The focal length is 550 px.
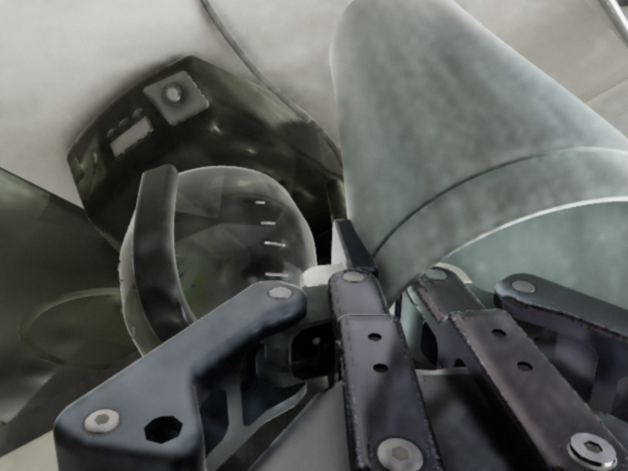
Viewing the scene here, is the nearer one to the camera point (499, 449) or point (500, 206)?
point (499, 449)

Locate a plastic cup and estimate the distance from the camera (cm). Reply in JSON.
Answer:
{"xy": [415, 58], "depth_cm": 16.9}

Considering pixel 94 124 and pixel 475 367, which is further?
pixel 94 124

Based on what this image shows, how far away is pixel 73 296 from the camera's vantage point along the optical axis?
57.0 centimetres

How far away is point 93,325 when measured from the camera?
63.0 centimetres

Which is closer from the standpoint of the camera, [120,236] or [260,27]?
[260,27]

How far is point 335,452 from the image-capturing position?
82 millimetres

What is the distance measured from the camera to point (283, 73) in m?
0.410

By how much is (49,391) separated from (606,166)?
79.4 centimetres

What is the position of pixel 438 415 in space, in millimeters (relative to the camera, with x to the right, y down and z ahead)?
(20, 29, 89)

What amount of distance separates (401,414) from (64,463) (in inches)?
2.00

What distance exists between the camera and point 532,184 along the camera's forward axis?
0.120 m

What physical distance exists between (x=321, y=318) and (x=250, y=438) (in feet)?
0.445

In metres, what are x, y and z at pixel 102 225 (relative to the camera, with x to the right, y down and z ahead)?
(-0.166, -0.008, 0.418)

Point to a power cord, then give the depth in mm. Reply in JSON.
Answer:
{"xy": [220, 27], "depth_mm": 358}

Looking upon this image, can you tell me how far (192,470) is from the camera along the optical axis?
0.081 metres

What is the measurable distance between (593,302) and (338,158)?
32.1 centimetres

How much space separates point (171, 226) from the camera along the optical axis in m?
0.296

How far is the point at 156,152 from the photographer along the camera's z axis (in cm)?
37.4
